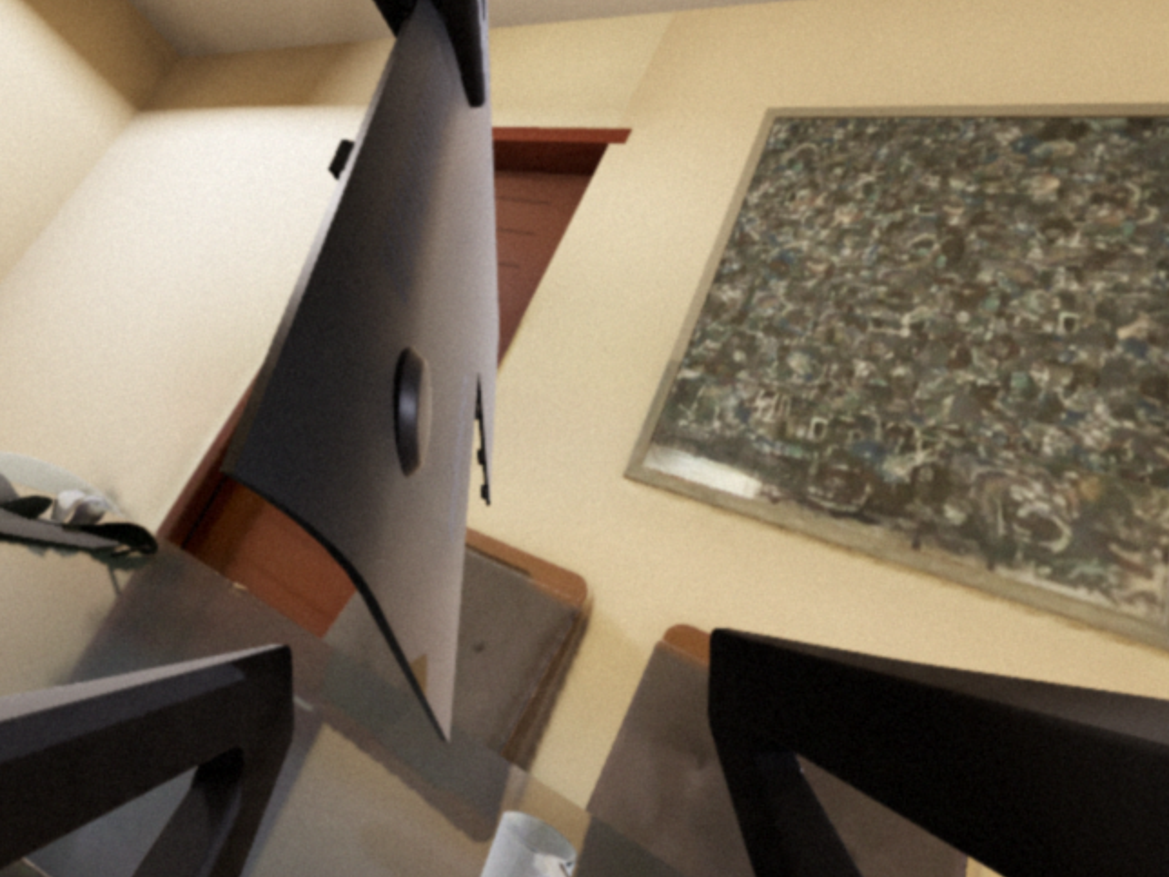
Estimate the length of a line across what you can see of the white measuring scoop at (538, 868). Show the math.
Physical size ≈ 5.3 cm
Edges: (483, 868), (573, 868)
Apparent size = 573 - 483 = 90 px
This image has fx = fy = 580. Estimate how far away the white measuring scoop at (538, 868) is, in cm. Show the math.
Depth = focal length × physical size / apparent size = 580 × 5.3 / 90 = 34.2 cm
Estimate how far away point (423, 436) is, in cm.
6.9
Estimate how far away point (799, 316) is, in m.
1.16
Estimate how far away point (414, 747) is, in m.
0.54
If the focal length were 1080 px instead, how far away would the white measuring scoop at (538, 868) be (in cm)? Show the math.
Depth = focal length × physical size / apparent size = 1080 × 5.3 / 90 = 63.6 cm
